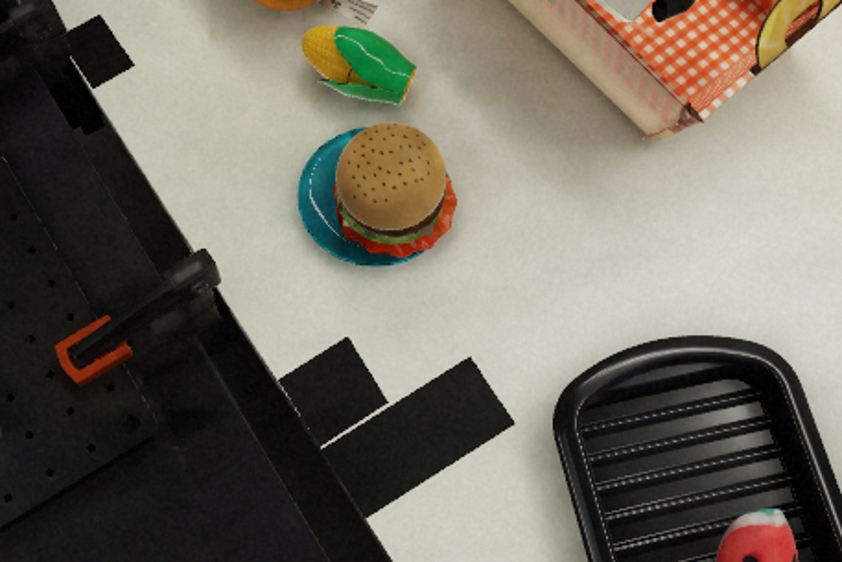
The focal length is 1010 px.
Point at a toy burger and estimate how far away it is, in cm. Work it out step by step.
Position in the image: (393, 203)
Edges: (369, 127), (411, 253)
Size in the image = √((411 - 369)² + (253 - 127)²) = 133 px
Actual size ≈ 8.4 cm
Distance from the camera = focal length · actual size / size in the image = 1010 · 8.4 / 133 = 63.8 cm
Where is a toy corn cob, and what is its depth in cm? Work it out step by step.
Position in the image: (369, 74)
Edges: (302, 50), (414, 75)
Size in the image = √((414 - 302)² + (75 - 50)²) = 115 px
Actual size ≈ 7.6 cm
Distance from the camera = focal length · actual size / size in the image = 1010 · 7.6 / 115 = 66.7 cm
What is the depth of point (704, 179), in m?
0.681
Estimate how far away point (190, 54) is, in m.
0.694
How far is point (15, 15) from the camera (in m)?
0.634
